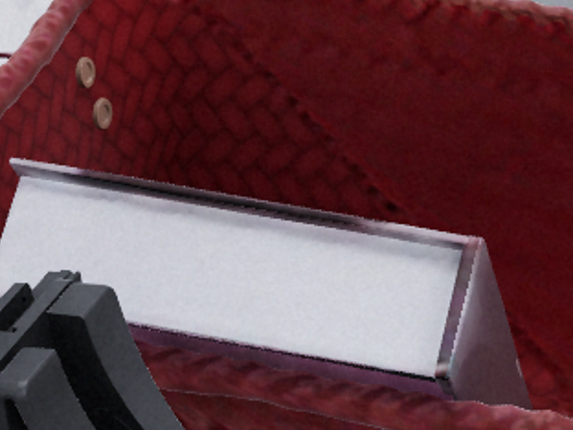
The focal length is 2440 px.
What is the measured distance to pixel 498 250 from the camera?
999 millimetres

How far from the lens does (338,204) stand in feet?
3.32

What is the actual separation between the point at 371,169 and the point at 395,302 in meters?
0.26

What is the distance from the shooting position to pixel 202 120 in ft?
3.31

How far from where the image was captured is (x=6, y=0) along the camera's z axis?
4.284 ft

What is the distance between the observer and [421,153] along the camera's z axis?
0.99m

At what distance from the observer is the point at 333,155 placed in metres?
1.00

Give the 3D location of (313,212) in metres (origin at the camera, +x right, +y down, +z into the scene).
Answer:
(0.008, -0.001, 0.758)

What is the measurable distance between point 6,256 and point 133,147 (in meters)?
0.22

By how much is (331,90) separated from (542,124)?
8.8cm

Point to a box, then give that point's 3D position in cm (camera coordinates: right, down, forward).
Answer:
(353, 313), at (2.1, 3.0, 74.8)

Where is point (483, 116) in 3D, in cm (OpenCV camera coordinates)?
(7.9, -3.9, 97.4)

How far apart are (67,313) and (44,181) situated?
4.63 inches

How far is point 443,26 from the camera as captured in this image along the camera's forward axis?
96.5cm

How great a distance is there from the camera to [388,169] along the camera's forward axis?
3.274 feet
